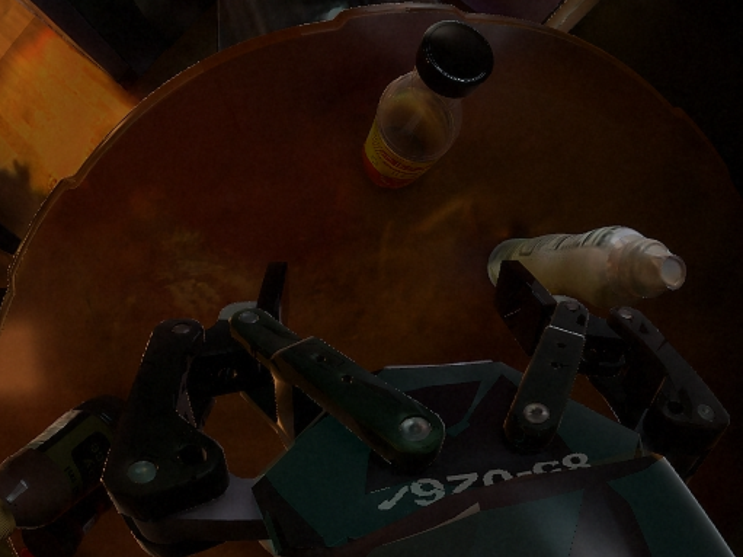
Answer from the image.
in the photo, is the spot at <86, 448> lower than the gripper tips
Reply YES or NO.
YES.
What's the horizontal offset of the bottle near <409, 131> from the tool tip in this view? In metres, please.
0.023 m to the right, roughly.
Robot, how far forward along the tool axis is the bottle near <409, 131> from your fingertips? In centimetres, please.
Roughly 8.8 cm.
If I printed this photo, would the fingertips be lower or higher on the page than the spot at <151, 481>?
In the photo, the fingertips appear higher than the spot at <151, 481>.
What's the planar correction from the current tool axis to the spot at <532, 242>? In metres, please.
Move 0.137 m to the right and 0.040 m down.
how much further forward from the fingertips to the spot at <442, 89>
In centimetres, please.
3.8 cm forward.
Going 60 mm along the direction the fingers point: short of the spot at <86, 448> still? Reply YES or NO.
NO
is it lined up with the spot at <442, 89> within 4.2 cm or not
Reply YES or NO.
NO
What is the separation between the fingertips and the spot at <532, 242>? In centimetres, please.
Looks like 18.8 cm.
